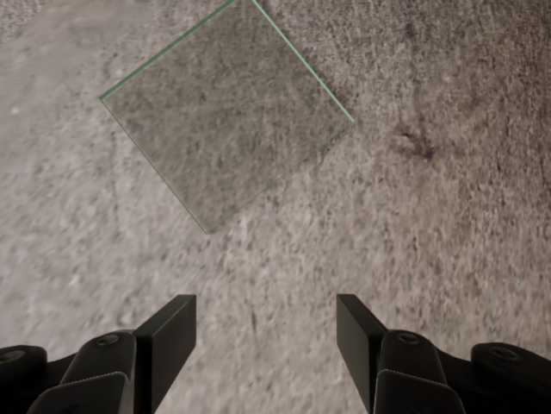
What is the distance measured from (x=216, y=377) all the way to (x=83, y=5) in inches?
13.46

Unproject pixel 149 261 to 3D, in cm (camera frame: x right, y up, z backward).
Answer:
(-10.9, -4.7, -20.8)

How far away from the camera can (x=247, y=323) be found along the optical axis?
0.687 feet

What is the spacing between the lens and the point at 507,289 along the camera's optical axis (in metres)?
0.212

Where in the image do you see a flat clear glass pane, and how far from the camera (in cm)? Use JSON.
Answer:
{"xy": [243, 114], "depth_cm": 20.6}

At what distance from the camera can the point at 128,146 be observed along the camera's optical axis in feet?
0.687

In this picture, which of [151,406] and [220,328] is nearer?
[151,406]

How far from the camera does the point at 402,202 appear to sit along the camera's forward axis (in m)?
0.213

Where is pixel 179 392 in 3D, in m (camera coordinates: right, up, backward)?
(-0.082, -0.158, -0.207)

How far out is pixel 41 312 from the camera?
206mm

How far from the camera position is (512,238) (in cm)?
21.3

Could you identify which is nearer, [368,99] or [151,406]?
[151,406]

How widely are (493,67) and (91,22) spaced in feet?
1.168

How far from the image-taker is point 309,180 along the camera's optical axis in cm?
21.2

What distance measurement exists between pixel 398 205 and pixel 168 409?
0.264 metres

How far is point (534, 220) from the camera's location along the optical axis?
213 mm

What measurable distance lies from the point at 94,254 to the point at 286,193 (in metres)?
0.173

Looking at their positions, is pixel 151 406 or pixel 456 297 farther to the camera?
pixel 456 297
